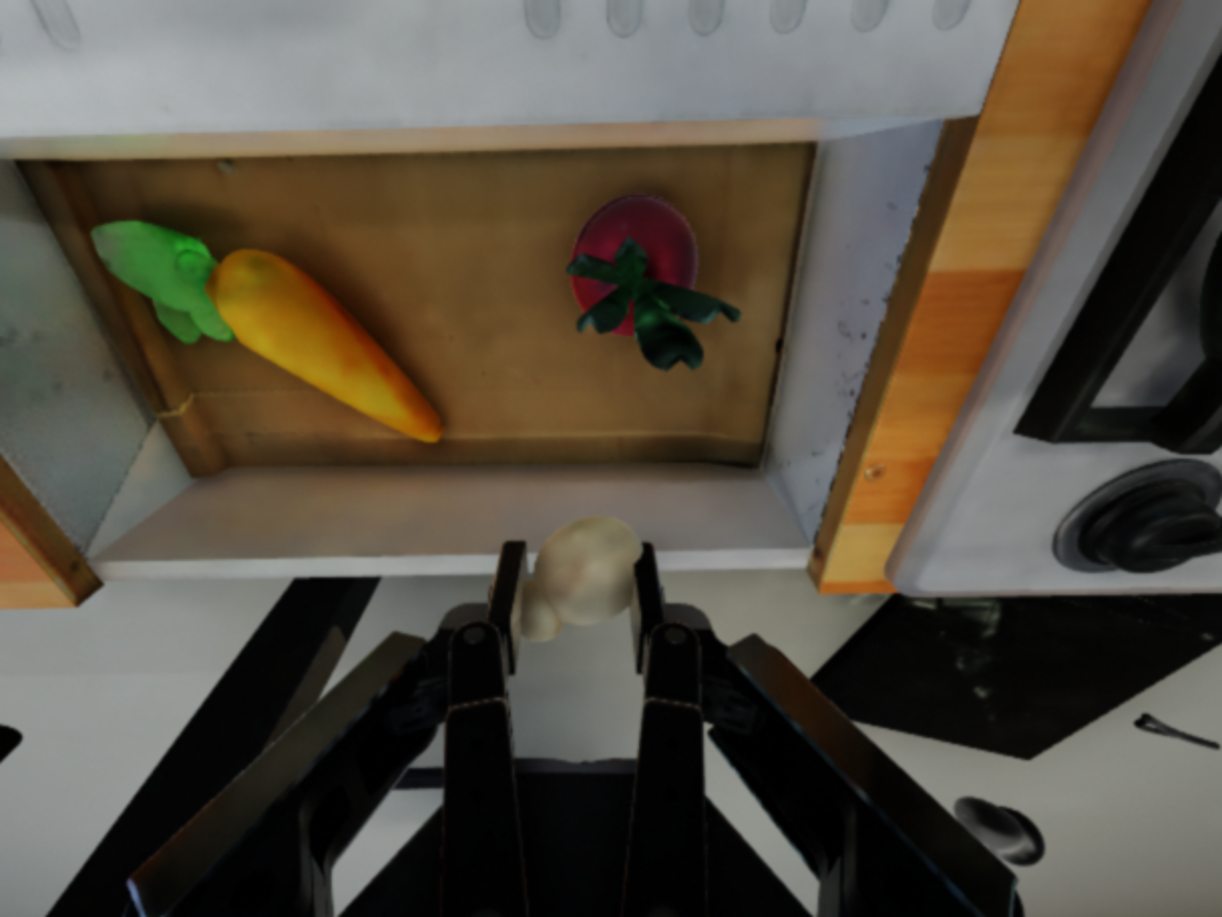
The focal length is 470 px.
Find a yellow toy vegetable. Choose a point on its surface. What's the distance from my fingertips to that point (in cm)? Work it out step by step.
Where the fingertips would meet: pixel (578, 563), depth ≈ 15.8 cm
Yellow toy vegetable: pixel (276, 312), depth ≈ 19.5 cm
Ahead = object depth - fingertip depth = 19.5 - 15.8 = 3.7 cm
Right of the fingertips ≈ -12.6 cm
Down from the fingertips ≈ -9.9 cm
Straight-line distance = √(ahead² + right² + down²) = √(3.7² + (-12.6)² + (-9.9)²) = 16.4 cm
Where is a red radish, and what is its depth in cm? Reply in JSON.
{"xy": [607, 268], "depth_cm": 12.8}
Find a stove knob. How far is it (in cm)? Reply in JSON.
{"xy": [1154, 533], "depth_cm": 15.3}
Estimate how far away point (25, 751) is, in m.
1.273
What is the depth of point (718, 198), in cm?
20.4
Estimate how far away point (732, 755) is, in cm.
11.5
